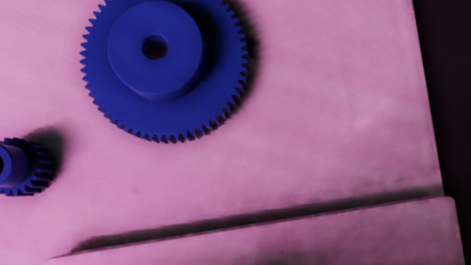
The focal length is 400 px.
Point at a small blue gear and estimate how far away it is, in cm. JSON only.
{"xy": [28, 161], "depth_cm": 14.4}
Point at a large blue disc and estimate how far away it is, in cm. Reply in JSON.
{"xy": [189, 74], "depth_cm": 13.6}
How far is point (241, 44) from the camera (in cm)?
14.7
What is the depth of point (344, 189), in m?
0.16
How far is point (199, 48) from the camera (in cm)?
13.6
